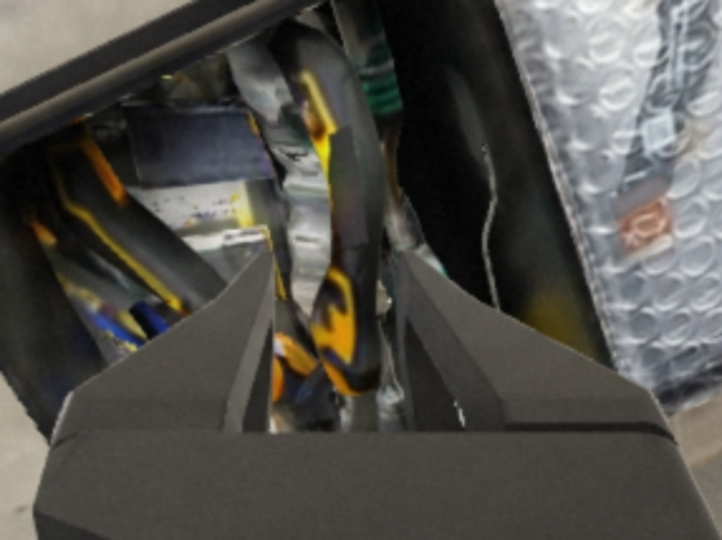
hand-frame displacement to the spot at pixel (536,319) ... 0.05 meters right, 0.03 meters down and 0.02 meters forward.
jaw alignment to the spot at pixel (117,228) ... 0.05 meters left and 0.01 meters up.
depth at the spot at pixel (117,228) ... 0.18 meters.
